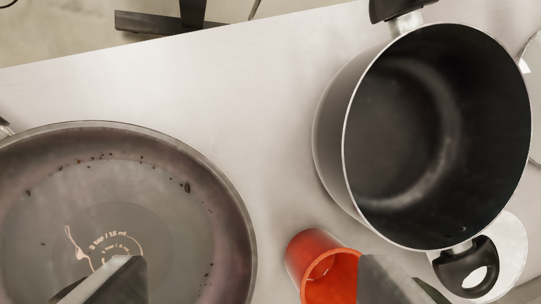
**Looking at this photo, what's the depth of the black pot at pixel (418,121) in mm? Number only.**
423

**Depth-wise, the surface at (429,22) or the surface at (340,94): which comes first?**
surface at (340,94)

**Compute the depth difference, the surface at (342,234) minus the surface at (62,220). [mm] Number only.**
102

**how far away is the surface at (263,271) from the camera in this shot
[mm] Number only.**
391

**What's the distance from my viewpoint to the surface at (390,183) in mm? Number only.**
423

